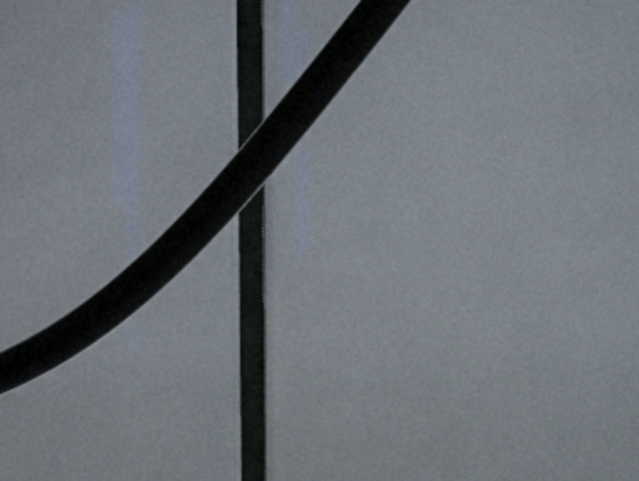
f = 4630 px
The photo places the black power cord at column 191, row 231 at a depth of 67cm.
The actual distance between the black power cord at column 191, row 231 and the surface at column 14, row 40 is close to 10cm.
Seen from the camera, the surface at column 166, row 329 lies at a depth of 80cm.
